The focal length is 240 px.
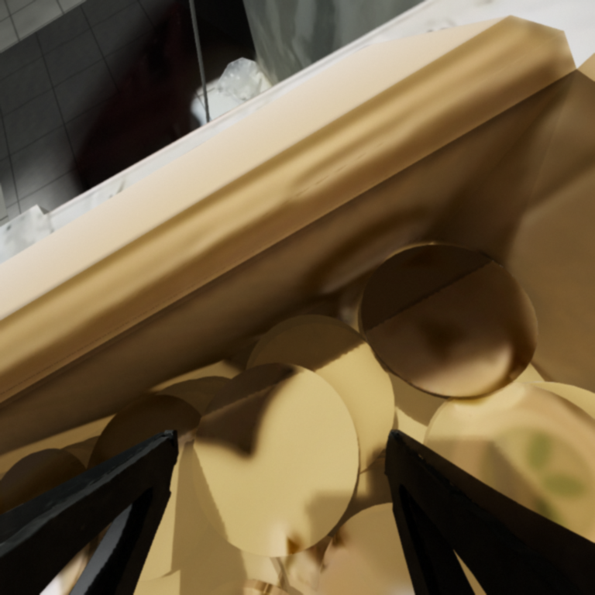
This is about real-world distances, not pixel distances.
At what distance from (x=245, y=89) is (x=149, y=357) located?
1.236 m

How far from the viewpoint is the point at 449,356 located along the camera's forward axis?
7.7cm

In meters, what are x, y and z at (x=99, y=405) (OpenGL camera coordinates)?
(-0.076, -0.041, -0.091)

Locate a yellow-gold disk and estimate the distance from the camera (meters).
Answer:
(244, 483), 0.075 meters

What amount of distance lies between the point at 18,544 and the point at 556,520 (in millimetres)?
117

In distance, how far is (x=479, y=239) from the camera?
3.75 inches

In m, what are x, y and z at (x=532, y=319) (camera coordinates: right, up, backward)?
(0.076, -0.007, -0.077)

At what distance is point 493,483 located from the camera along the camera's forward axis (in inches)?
2.71

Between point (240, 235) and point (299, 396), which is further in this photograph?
point (299, 396)

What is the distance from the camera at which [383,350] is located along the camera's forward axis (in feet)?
0.269

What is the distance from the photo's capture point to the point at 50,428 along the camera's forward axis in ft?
0.283

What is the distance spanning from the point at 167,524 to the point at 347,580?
0.190 ft

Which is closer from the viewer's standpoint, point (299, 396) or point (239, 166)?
point (239, 166)

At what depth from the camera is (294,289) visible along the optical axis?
84mm

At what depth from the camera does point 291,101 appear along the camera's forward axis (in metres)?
0.091

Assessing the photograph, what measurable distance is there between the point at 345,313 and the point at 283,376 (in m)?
0.049

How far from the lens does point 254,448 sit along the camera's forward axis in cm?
7.9

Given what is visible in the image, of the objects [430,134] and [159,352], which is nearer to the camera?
[430,134]
